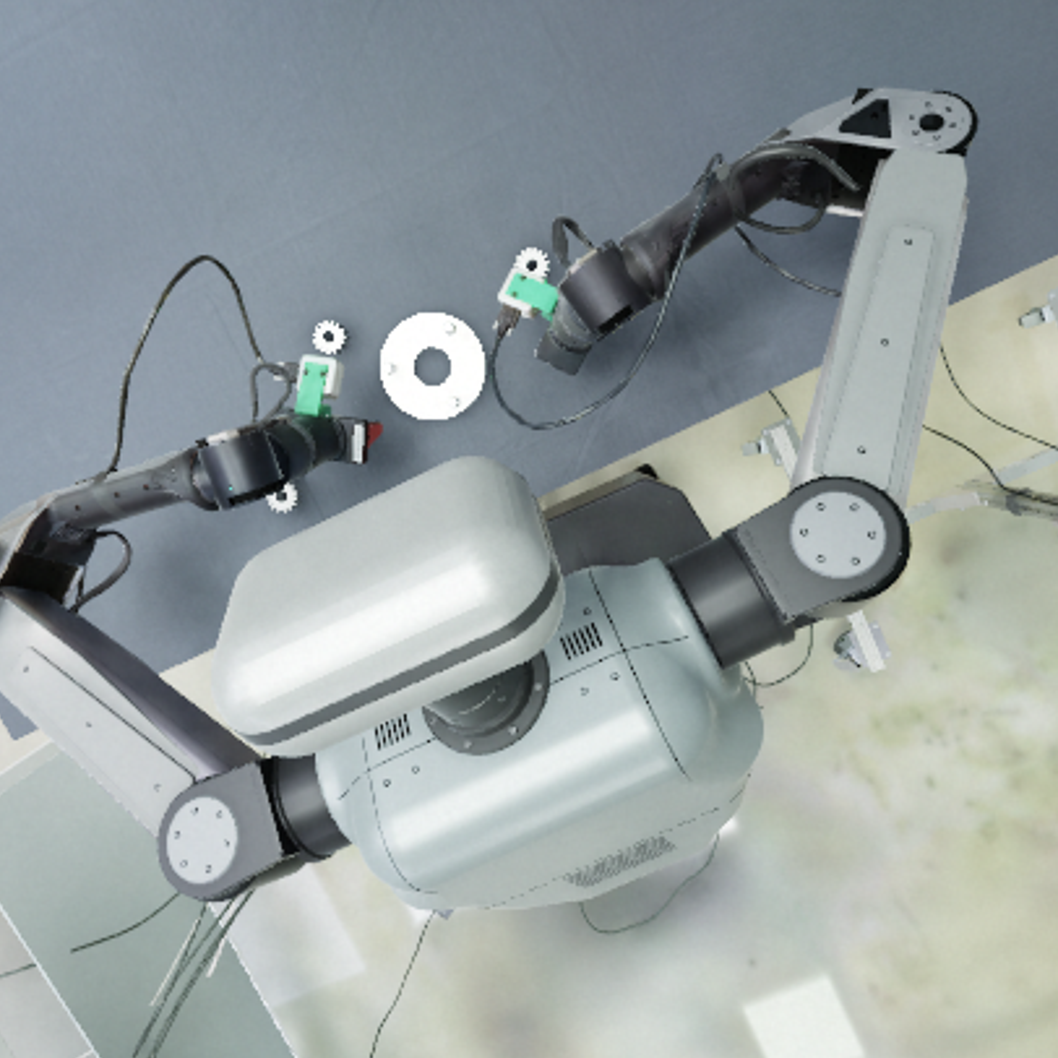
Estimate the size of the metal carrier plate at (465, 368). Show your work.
Real size ≈ 13.5 cm
Edges: (432, 313), (432, 418)
Apparent size = 418 − 313 = 105 px
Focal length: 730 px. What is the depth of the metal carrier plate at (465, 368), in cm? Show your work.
Distance from the camera = focal length × real size / apparent size = 730 × 13.5 / 105 = 93.9 cm
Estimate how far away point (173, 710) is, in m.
0.621
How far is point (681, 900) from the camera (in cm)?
201.5
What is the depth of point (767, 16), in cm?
88.6
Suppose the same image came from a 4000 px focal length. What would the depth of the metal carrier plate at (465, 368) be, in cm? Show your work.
Distance from the camera = focal length × real size / apparent size = 4000 × 13.5 / 105 = 514.3 cm
